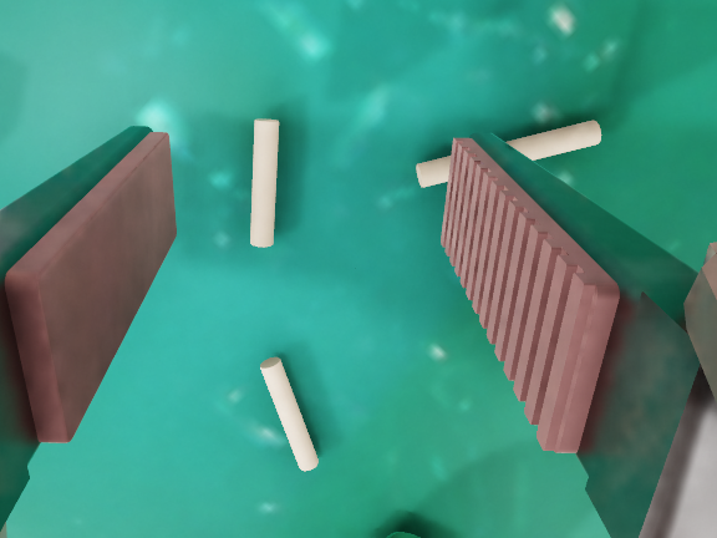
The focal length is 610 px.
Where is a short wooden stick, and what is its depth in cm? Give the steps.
Position in the image: (305, 445)
Edges: (268, 358), (310, 469)
Apparent size = √((310 - 268)² + (469 - 358)²) = 119 px
Physical size ≈ 3.0 cm
Depth = focal length × physical size / apparent size = 610 × 3.0 / 119 = 15.4 cm
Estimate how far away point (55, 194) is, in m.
0.071
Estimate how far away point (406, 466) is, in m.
0.158
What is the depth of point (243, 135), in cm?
13.2
